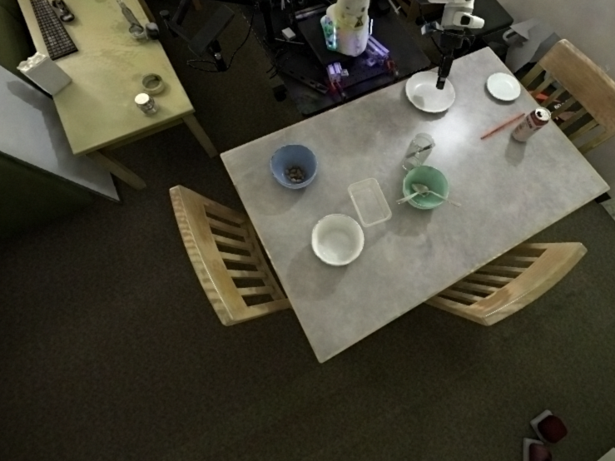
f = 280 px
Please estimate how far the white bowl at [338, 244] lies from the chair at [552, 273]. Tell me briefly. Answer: Approximately 621 mm.
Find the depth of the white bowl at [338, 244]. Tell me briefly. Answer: About 884 mm from the camera.
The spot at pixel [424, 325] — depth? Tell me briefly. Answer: That's 1493 mm.
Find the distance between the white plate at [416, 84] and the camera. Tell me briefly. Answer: Somewhere near 1046 mm.
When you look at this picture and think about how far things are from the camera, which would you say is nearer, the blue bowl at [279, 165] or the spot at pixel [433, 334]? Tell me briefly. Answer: The blue bowl at [279, 165] is closer.
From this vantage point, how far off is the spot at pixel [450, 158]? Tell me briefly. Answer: It's 955 mm away.
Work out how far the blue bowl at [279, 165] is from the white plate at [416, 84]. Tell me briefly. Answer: About 642 mm, straight-line.
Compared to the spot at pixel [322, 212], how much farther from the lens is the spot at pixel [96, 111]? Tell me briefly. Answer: It's 561 mm farther away.
